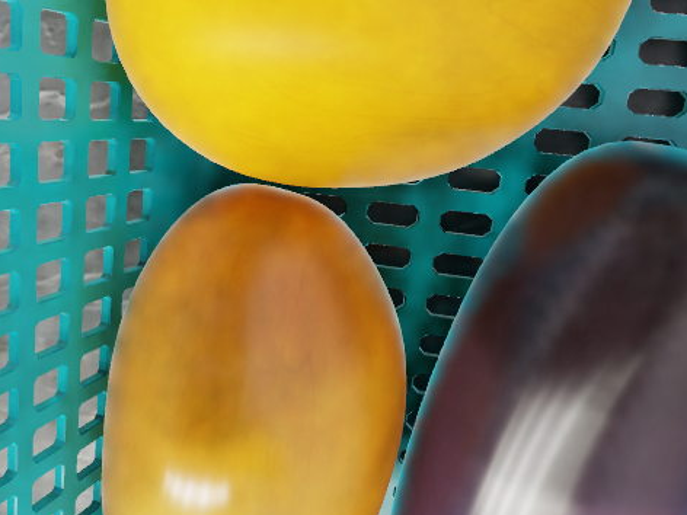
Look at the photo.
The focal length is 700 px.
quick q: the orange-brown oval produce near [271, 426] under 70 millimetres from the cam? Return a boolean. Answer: false
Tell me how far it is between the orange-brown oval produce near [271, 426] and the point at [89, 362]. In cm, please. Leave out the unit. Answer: 8.1
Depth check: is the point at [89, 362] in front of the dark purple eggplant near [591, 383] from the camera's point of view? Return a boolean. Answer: false
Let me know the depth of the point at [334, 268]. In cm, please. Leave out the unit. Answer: 12.5
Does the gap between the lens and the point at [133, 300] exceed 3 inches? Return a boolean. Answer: true
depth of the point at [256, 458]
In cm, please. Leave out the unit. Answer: 11.5
